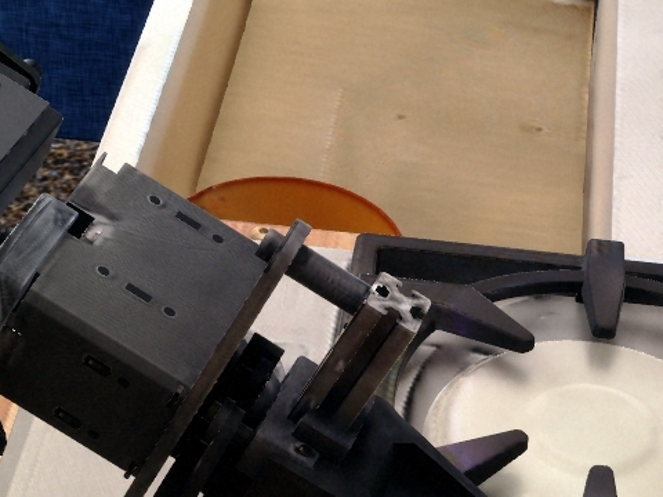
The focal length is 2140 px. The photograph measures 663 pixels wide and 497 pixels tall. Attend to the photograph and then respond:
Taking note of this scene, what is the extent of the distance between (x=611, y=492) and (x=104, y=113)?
1059mm

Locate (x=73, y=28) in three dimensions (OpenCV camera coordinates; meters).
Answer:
(-0.177, -0.152, 1.476)

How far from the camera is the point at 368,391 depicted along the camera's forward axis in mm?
374

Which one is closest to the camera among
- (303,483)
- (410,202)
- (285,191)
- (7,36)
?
(303,483)

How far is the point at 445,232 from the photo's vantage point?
2.563 ft

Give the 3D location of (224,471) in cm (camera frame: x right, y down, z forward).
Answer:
(-2.0, 4.1, 39.6)

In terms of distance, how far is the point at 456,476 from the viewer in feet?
1.310

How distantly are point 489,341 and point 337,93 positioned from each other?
1.057 ft

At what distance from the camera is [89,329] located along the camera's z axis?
1.253 ft

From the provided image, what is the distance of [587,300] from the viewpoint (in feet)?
1.818

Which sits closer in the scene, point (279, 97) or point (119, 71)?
point (279, 97)

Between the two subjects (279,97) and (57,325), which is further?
(279,97)

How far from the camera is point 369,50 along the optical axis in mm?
879

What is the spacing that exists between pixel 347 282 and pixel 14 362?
0.219 ft

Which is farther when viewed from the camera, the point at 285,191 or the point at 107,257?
the point at 285,191

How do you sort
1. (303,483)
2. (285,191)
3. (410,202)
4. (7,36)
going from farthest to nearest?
(7,36), (410,202), (285,191), (303,483)

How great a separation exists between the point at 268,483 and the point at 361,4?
1.782 ft

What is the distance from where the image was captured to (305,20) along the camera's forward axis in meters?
0.891

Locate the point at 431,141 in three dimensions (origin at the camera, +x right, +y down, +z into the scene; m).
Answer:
(0.039, -0.041, 0.829)

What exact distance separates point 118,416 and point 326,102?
18.23 inches

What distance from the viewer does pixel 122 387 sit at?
0.386m

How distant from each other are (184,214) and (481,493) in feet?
0.254

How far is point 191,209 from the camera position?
41.2 centimetres
